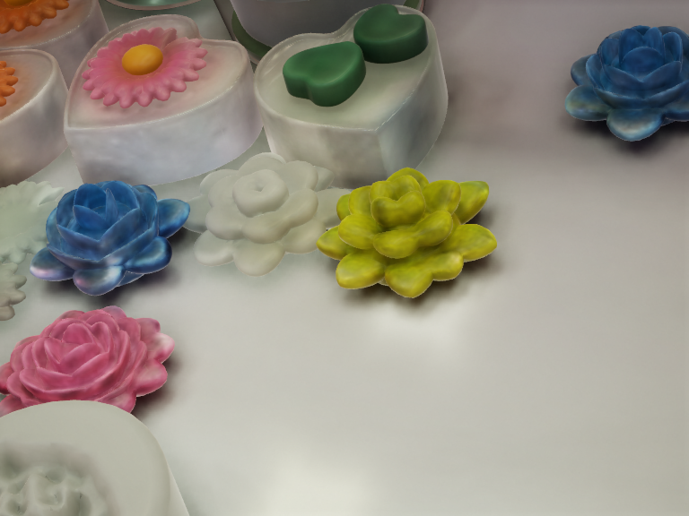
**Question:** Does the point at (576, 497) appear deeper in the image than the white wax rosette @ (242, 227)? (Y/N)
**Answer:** N

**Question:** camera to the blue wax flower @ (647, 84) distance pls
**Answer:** 365 mm

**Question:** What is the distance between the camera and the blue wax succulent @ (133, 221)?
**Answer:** 362 mm

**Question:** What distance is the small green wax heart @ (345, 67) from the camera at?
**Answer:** 368 mm

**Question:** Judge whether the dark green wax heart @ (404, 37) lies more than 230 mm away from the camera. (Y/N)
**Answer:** Y

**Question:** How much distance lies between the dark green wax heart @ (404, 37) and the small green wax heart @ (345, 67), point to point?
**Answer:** 15 mm

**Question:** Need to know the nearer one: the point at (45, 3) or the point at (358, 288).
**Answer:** The point at (358, 288)

